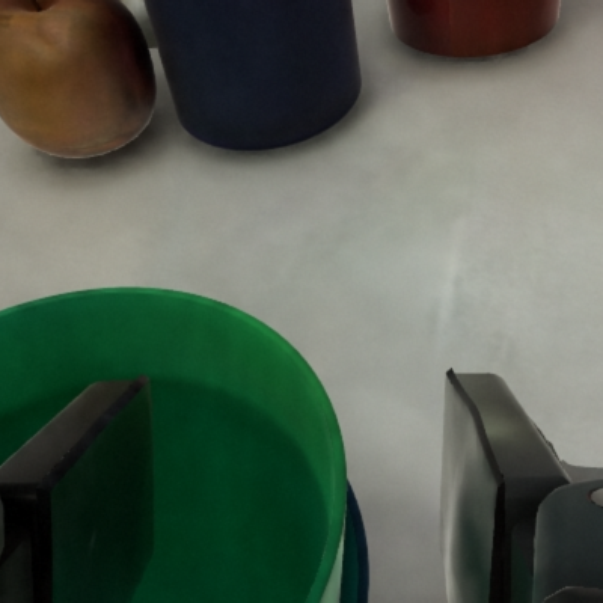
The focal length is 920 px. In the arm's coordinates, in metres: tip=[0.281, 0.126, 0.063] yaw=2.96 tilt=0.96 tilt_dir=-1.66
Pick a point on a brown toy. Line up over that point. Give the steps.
Brown toy: at (50, 59)
Going straight down, the gripper lands at: (328, 579)
Gap right in the image ~ -0.100 m
Gap up in the image ~ 0.212 m
Image right, in the arm's axes = (cos(yaw), sin(yaw)) = (cos(2.96), sin(2.96)) = (-0.984, 0.181)
Image up, in the arm's axes = (-sin(yaw), cos(yaw)) = (-0.181, -0.984)
Move = gap right * image right + gap up * image up = -0.100 * (-0.984, 0.181) + 0.212 * (-0.181, -0.984) = (0.060, -0.227) m
Target = tip + move = (0.281, 0.126) + (0.060, -0.227) = (0.341, -0.101) m
Distance to move = sqrt(0.060**2 + (-0.227)**2) = 0.235 m
Lined up already (within 0.02 m)? 0.235 >= 0.02, so no
